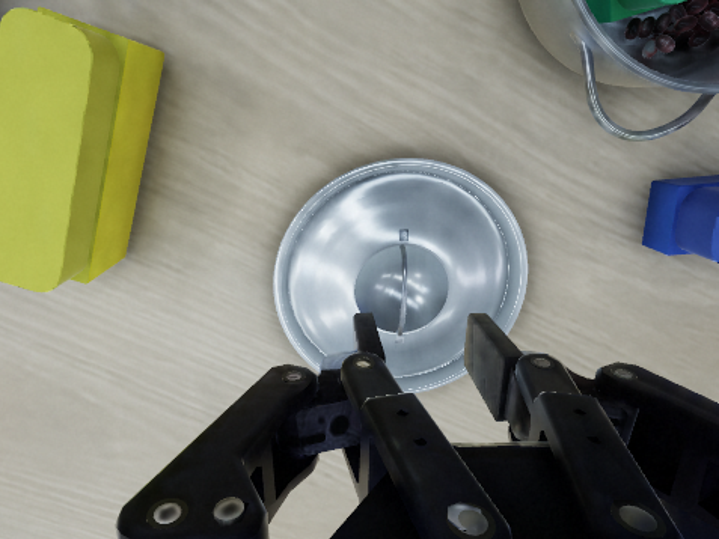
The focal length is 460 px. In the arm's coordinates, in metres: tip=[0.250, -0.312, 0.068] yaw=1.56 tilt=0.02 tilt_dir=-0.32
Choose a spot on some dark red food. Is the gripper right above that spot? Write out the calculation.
Dark red food: at (641, 30)
Going straight down, the gripper lands at: (394, 279)
Error right in the picture ≈ 0.094 m
Error up in the picture ≈ 0.108 m
Picture right, in the arm's axes = (cos(yaw), sin(yaw)) = (cos(1.56), sin(1.56)) = (0.011, 1.000)
Picture up, in the arm's axes = (-sin(yaw), cos(yaw)) = (-1.000, 0.011)
Move = error right * picture right + error up * picture up = 0.094 * (0.011, 1.000) + 0.108 * (-1.000, 0.011) = (-0.107, 0.095) m
Goal = tip + move = (0.250, -0.312) + (-0.107, 0.095) = (0.143, -0.217) m
Length of the move = sqrt((-0.107)^2 + 0.095^2) = 0.143 m
Lined up (within 0.02 m)? 0.143 >= 0.02, so no
